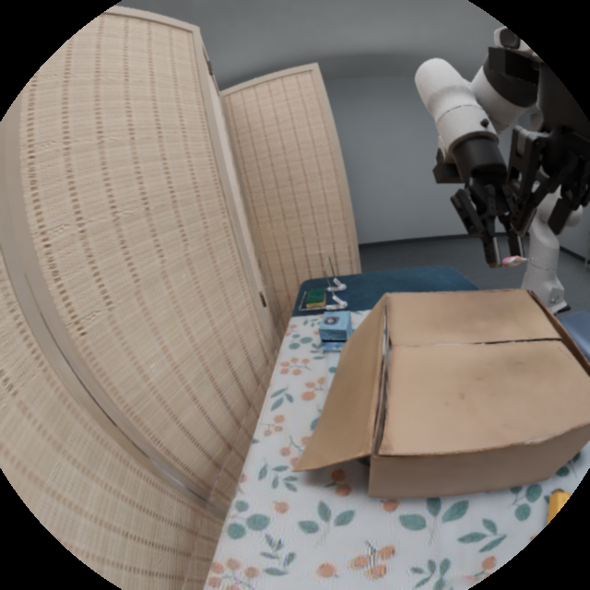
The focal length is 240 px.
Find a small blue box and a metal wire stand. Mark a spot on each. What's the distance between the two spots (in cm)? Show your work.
Small blue box: pixel (336, 334), depth ~ 56.3 cm
Metal wire stand: pixel (336, 306), depth ~ 77.7 cm
Difference across the image ~ 6.8 cm
Depth difference = 77.7 - 56.3 = 21.4 cm
Straight-line distance = sqrt(difference across the image**2 + depth difference**2) = sqrt(6.8**2 + 21.4**2) = 22.5 cm
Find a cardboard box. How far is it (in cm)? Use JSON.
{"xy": [494, 396], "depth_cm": 17.5}
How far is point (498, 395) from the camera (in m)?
0.173
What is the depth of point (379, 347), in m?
0.313
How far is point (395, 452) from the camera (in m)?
0.163
